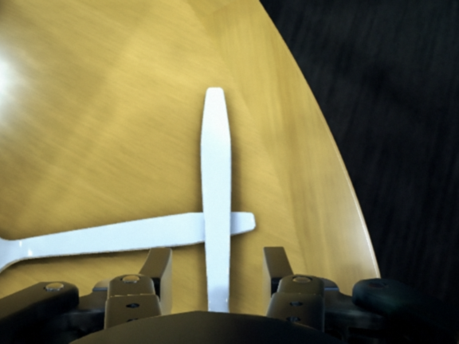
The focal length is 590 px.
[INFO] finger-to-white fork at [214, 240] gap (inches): 2
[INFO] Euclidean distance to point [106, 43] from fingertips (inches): 5
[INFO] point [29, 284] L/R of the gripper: left
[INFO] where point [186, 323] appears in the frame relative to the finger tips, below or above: below
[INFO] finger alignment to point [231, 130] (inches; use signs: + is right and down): [+0, -2]
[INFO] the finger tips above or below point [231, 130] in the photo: below
